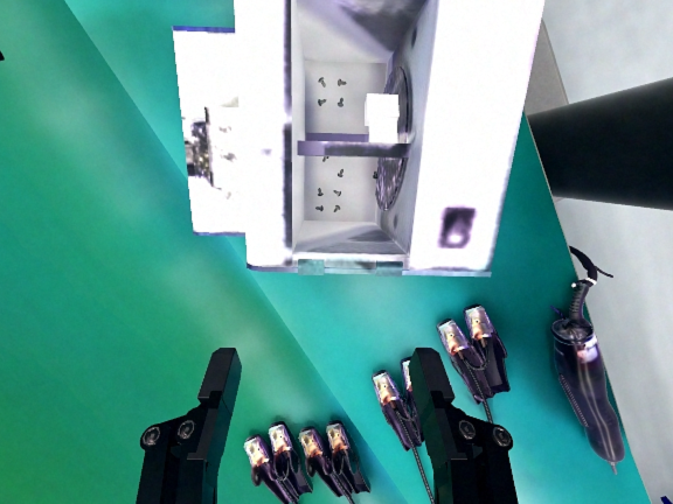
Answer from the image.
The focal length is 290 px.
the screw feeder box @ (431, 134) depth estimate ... 12.0 cm.
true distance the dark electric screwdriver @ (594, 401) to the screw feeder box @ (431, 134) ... 37.6 cm.
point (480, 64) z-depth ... 11.4 cm.
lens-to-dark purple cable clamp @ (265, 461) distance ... 35.7 cm.
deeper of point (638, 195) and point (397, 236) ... Point (638, 195).
